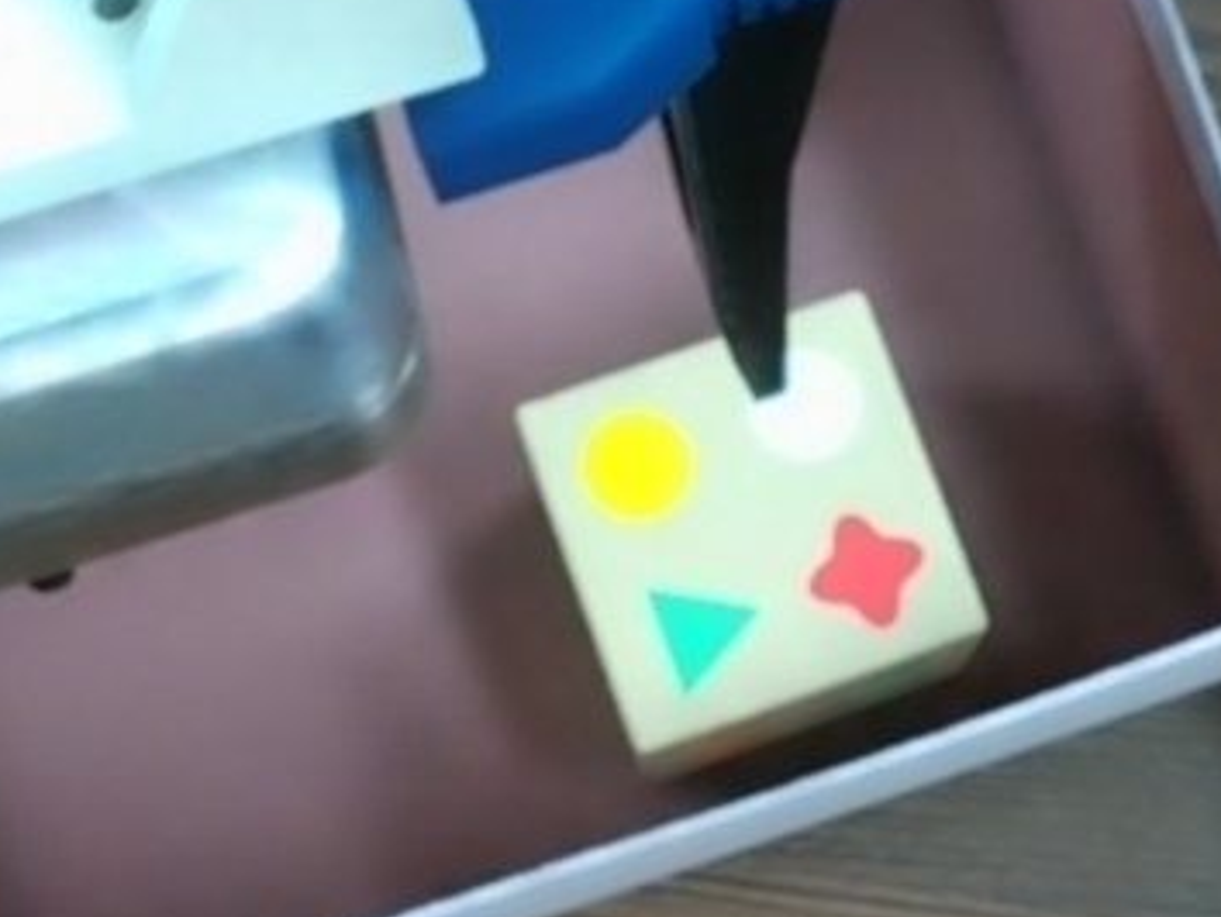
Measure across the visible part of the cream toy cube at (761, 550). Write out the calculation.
True size ~ 5.7 cm
Edges: (688, 348), (823, 719)
Apparent size = sqrt((823 - 688)**2 + (719 - 348)**2) = 395 px
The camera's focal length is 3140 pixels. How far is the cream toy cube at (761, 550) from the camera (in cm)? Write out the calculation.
Distance = focal length * true size / apparent size = 3140 * 5.7 / 395 = 45.3 cm
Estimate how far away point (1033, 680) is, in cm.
46.8
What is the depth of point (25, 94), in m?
0.19
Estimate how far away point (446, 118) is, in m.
0.20
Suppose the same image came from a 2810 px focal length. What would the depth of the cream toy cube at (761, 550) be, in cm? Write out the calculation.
Distance = focal length * true size / apparent size = 2810 * 5.7 / 395 = 40.5 cm
